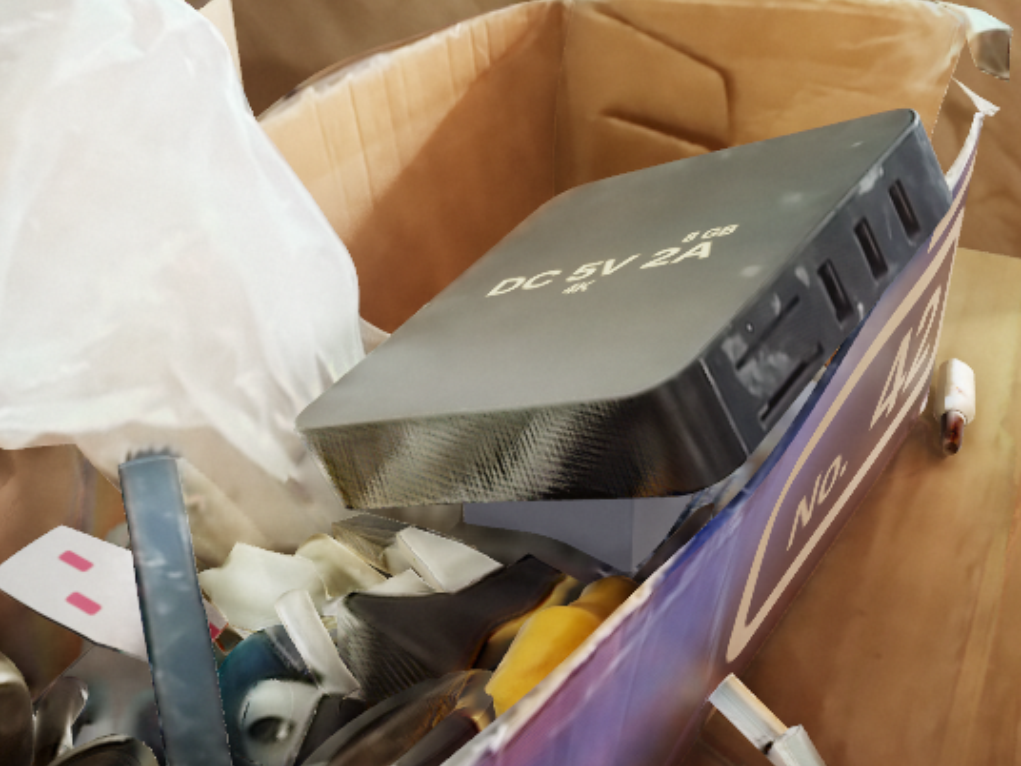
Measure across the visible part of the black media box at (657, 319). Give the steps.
Real size ≈ 13.3 cm
Edges: (443, 504), (905, 108)
Size in the image = √((905 - 443)² + (504 - 108)²) = 608 px
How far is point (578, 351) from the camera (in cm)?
28.3
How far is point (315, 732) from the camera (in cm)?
28.6
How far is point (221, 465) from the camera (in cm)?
33.9
